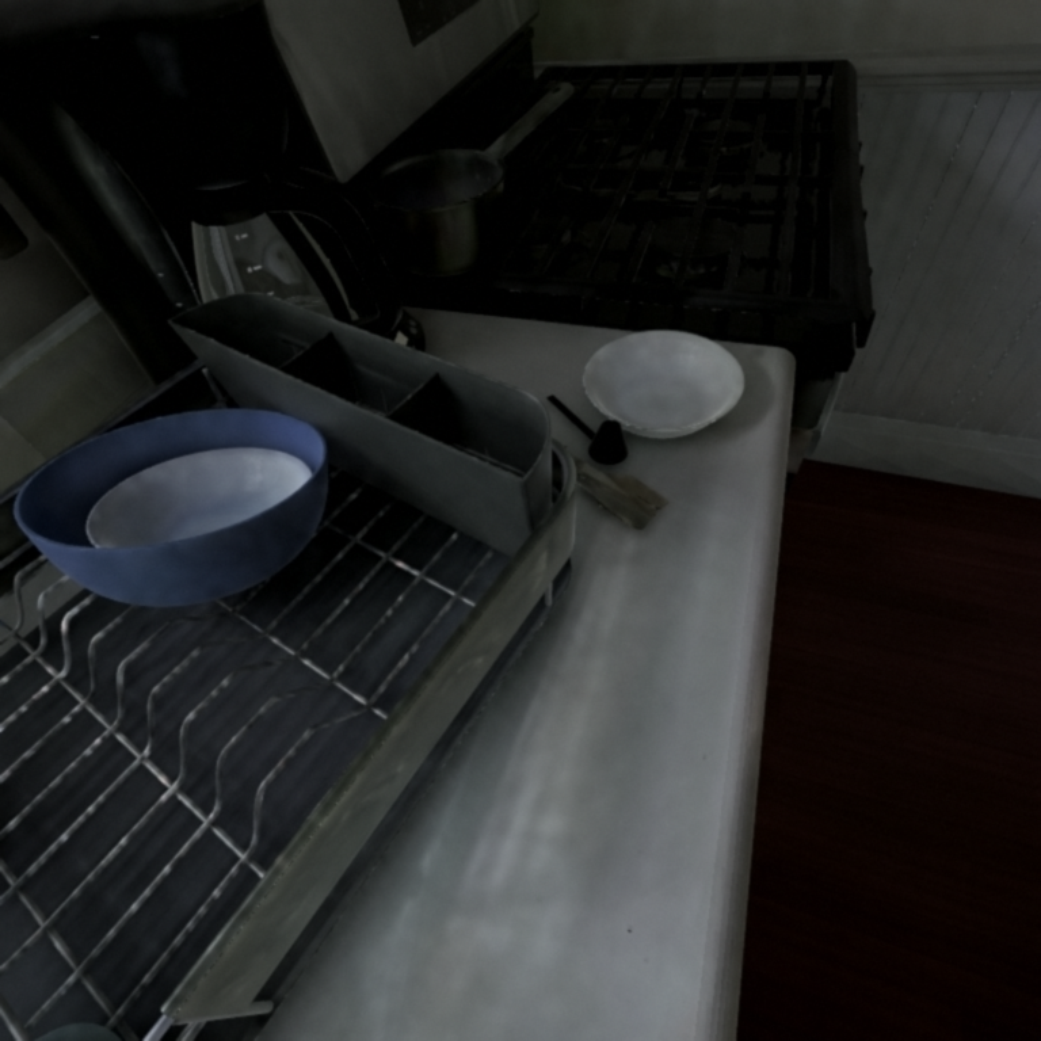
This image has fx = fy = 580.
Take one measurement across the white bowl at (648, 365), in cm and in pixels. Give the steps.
Physical size ≈ 13.5 cm
Opposite edges: (584, 384), (744, 384)
Apparent size = 744 - 584 = 160 px
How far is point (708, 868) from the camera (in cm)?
30.9
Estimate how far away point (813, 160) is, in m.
0.84
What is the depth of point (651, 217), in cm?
82.3
